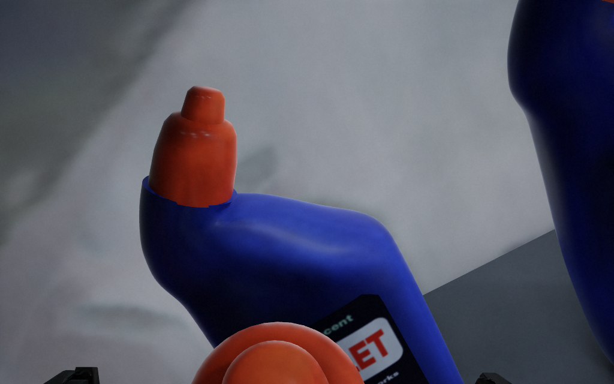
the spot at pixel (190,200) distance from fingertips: 13 centimetres
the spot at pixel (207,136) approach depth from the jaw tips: 12 centimetres
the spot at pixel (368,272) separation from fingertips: 14 centimetres
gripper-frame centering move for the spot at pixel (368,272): 3 centimetres right, then 6 centimetres down
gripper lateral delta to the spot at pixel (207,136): 3 centimetres left
